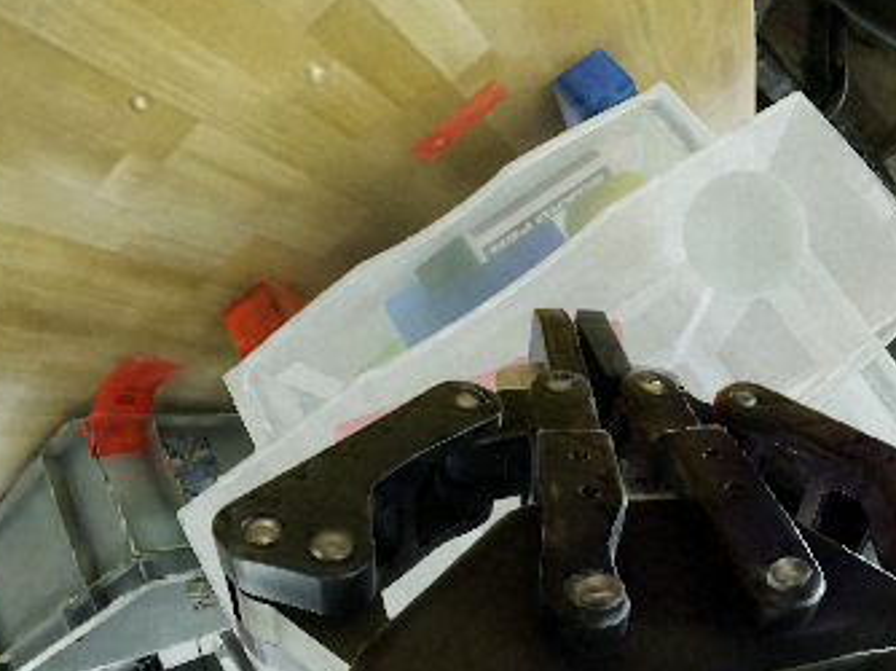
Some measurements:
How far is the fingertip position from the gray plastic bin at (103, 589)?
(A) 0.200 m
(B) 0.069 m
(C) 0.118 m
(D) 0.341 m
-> (D)
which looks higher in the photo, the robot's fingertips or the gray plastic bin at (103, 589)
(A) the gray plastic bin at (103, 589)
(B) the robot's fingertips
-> (B)
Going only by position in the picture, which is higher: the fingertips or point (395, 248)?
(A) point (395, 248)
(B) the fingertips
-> (A)
